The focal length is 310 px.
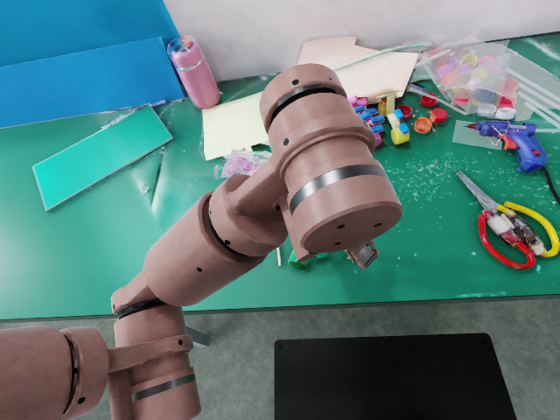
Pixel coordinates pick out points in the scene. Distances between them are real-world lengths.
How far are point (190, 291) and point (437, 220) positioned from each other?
46.4 centimetres

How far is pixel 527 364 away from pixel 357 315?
22.01 inches

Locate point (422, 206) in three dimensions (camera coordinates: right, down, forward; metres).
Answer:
(0.257, -0.006, 0.569)

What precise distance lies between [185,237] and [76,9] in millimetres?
752

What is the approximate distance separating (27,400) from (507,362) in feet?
4.339

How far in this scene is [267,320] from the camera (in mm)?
1245

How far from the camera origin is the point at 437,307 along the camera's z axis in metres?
1.173

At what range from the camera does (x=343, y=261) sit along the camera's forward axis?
0.542 m

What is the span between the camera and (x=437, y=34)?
29.06 inches

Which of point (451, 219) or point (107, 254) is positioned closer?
point (451, 219)

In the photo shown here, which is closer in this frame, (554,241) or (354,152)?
(354,152)

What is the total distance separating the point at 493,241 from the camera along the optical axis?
0.519m

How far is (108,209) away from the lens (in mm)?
678

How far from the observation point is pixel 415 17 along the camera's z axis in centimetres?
70.4

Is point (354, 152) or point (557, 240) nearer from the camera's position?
point (354, 152)

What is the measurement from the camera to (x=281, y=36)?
0.733 meters

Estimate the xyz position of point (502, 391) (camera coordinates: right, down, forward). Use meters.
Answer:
(0.533, 0.435, 0.753)
